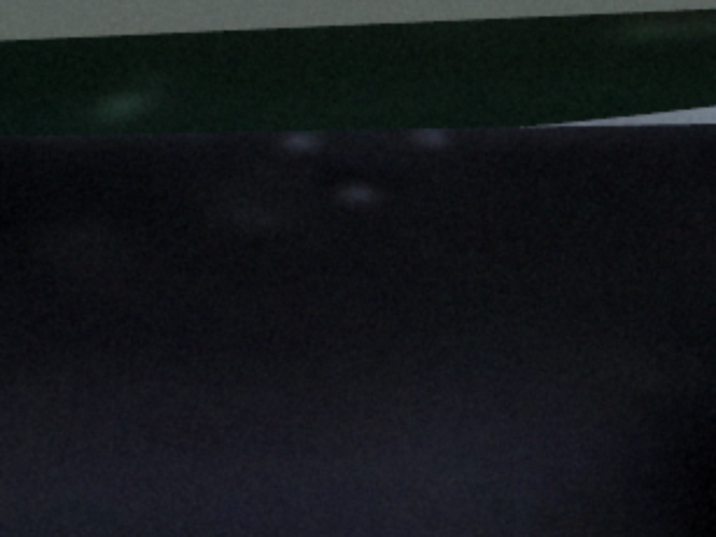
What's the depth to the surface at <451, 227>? Close to 74.5 cm.
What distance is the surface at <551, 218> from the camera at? I'd estimate 74.6 cm.
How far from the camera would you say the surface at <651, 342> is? The depth is 72.0 cm.
